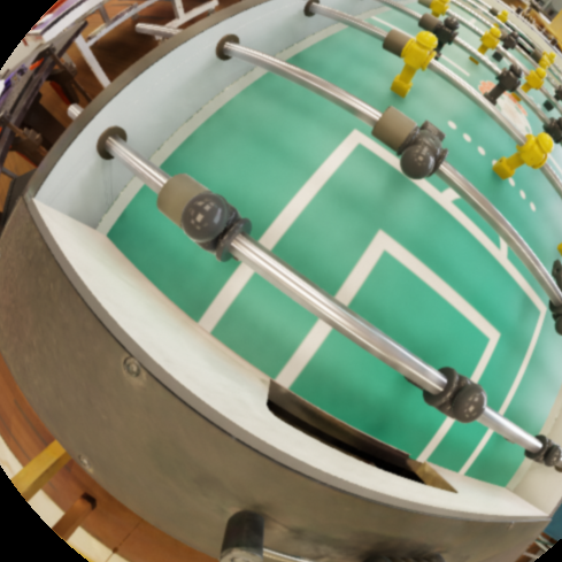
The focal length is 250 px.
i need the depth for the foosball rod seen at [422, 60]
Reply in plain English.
Along the camera's viewing axis, the foosball rod seen at [422, 60] is 0.173 m out.

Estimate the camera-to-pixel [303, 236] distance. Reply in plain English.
Looking through the camera, pixel [303, 236] is about 0.234 m away.

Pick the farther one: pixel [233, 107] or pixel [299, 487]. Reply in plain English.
Between pixel [233, 107] and pixel [299, 487], the greater distance from the camera belongs to pixel [233, 107].

